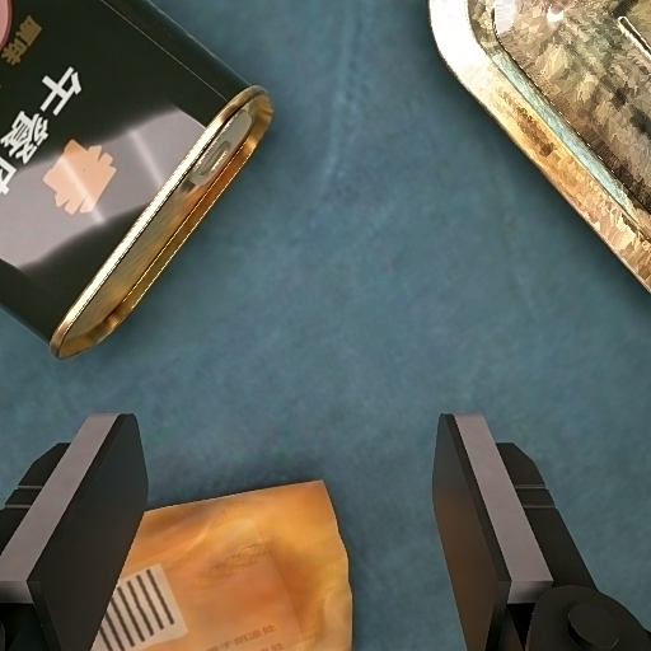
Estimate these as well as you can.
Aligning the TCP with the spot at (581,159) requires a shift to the right.
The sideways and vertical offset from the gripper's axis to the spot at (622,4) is 4.1 in right and 3.0 in up.
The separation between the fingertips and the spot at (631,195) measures 6.3 in.
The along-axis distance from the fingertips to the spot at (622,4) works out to 5.3 in.
